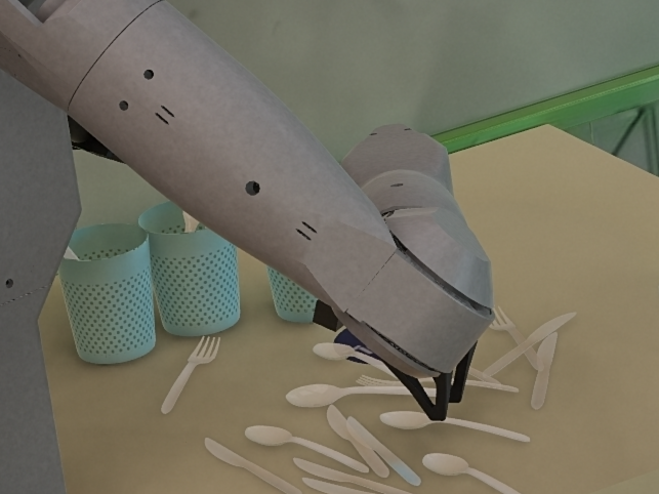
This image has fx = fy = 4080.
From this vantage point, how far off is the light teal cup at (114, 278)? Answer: ~380 centimeters.
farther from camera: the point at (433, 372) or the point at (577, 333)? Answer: The point at (577, 333).
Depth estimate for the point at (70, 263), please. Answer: ~380 centimeters.
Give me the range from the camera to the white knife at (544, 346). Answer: ~375 centimeters.
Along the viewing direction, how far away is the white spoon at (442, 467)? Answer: ~353 centimeters.
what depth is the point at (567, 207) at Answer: ~407 centimeters.
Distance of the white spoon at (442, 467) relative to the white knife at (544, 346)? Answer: ~26 centimeters.
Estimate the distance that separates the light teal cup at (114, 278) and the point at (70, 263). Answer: ~4 centimeters.
